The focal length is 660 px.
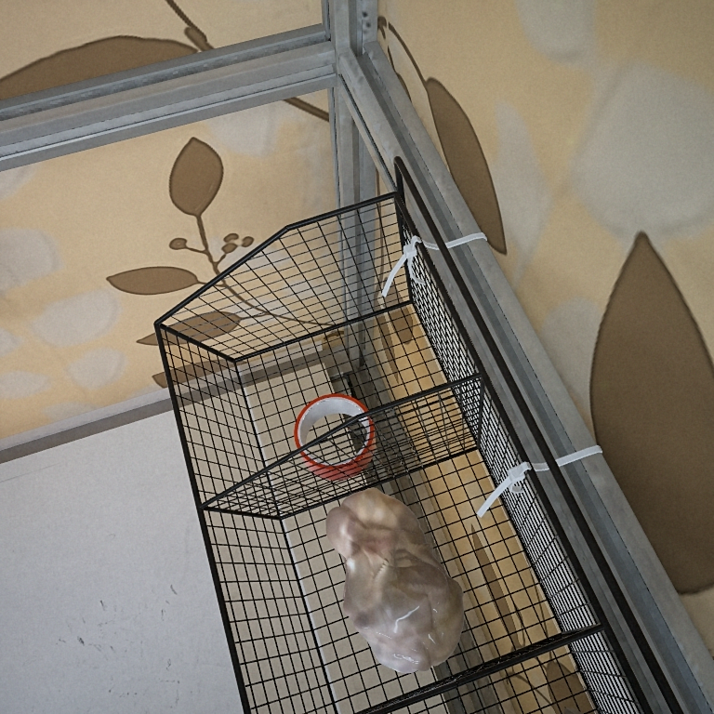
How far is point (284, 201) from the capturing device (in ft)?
1.924

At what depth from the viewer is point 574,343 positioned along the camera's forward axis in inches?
11.82

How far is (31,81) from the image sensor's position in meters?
0.414

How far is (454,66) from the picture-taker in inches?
13.16

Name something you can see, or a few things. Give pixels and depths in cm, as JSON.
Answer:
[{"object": "plastic bag", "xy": [379, 602], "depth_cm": 33.4}]

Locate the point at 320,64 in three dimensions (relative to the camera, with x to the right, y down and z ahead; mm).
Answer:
(-24, -195, 438)

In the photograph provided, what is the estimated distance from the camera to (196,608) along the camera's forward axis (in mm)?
671

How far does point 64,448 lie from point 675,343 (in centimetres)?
69.7

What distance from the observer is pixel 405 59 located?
399 millimetres

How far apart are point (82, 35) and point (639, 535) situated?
0.415m

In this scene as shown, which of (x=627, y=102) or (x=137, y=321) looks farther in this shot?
(x=137, y=321)

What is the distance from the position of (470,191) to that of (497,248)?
38 millimetres

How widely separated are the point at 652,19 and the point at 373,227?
42.7 centimetres

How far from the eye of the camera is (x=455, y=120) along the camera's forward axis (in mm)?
354

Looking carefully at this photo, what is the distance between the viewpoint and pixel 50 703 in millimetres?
634

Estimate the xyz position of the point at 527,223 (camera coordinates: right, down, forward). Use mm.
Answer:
(80, -63, 308)

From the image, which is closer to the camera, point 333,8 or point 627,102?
point 627,102

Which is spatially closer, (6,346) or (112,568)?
(6,346)
